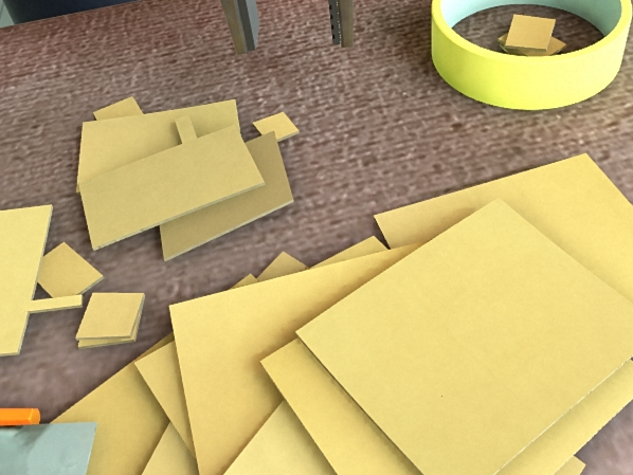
How far off is the yellow cardboard rectangle at (227, 160) from the spot at (466, 299)? 0.115 metres
How far is the yellow cardboard rectangle at (227, 160) from where the picture was taken? 0.292 metres
How far from the camera would you say the spot at (147, 324) is? 0.255 metres
